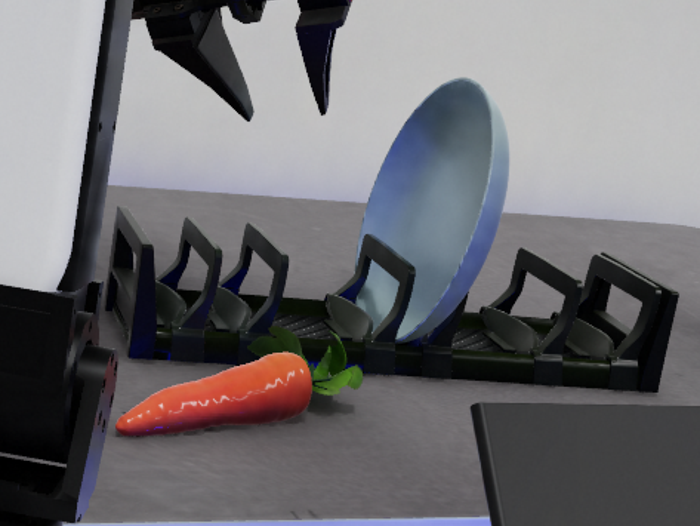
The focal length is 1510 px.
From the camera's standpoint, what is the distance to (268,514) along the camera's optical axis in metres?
0.79

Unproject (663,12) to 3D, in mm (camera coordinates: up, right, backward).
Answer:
(275, 345, -1716)

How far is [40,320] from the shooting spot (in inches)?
21.83

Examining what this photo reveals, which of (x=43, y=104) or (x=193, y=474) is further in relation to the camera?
(x=193, y=474)

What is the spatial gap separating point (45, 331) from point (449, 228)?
0.57 meters

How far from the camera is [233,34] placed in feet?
4.99

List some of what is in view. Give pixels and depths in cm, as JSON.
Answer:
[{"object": "carrot", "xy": [274, 383], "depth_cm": 91.4}, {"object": "black plate rack", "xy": [157, 331], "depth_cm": 100.4}]

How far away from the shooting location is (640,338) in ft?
3.65

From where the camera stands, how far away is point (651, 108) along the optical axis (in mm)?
1747

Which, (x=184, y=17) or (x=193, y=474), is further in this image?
(x=184, y=17)

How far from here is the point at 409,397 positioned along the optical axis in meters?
1.02

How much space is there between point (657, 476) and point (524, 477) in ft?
0.19

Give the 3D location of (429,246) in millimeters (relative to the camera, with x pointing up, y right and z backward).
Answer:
(12, 58, -1115)

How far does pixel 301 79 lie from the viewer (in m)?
1.56

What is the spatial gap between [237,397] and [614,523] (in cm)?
37.1

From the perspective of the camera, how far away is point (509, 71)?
1.66 metres

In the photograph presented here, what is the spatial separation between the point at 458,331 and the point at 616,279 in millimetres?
125

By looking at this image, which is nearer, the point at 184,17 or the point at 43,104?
the point at 43,104
